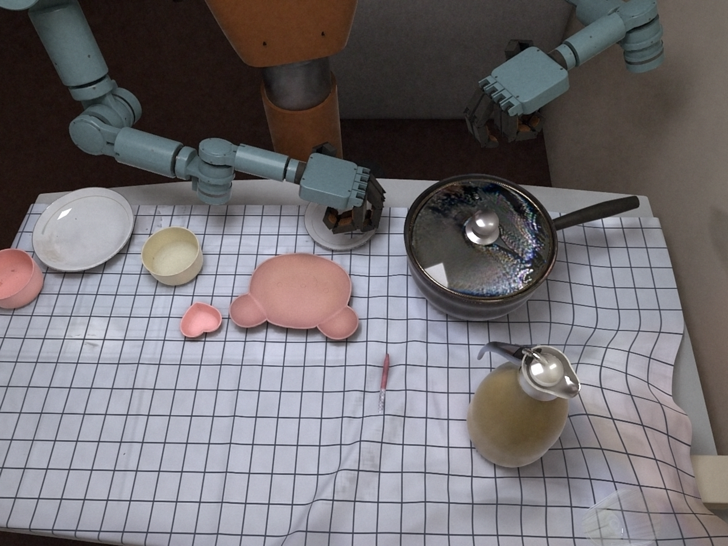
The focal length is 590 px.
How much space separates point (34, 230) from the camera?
1.170 metres

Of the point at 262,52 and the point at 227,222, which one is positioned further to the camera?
the point at 227,222

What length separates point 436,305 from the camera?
3.489 feet

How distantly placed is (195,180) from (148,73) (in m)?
1.615

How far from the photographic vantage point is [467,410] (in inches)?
39.64

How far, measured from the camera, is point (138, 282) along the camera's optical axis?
1146 millimetres

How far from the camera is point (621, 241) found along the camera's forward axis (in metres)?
1.166

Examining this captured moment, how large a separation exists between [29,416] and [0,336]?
0.587 ft

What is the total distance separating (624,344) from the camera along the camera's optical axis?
1.051 metres

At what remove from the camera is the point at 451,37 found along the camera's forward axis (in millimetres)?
1908

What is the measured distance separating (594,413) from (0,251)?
3.664ft

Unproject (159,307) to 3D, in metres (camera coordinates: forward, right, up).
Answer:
(1.117, -0.386, -0.066)

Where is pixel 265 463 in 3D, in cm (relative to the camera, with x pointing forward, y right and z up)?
(97.3, -16.1, -31.3)

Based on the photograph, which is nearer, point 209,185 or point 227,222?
point 209,185

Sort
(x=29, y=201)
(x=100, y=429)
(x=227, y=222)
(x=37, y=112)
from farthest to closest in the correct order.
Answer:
1. (x=37, y=112)
2. (x=29, y=201)
3. (x=227, y=222)
4. (x=100, y=429)

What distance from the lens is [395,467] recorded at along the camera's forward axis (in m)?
0.963

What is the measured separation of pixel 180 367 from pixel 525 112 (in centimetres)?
74.0
